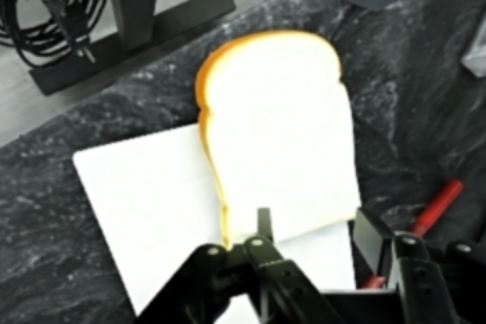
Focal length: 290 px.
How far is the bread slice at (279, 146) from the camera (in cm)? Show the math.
Real size ~ 13.1 cm
Opposite edges: (256, 33), (298, 235)
Apparent size = sqrt((298 - 256)**2 + (235 - 33)**2) = 206 px
Distance = focal length * real size / apparent size = 290 * 13.1 / 206 = 18.4 cm
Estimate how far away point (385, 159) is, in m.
0.265
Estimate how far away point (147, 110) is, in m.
0.195
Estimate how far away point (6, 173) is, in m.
0.180
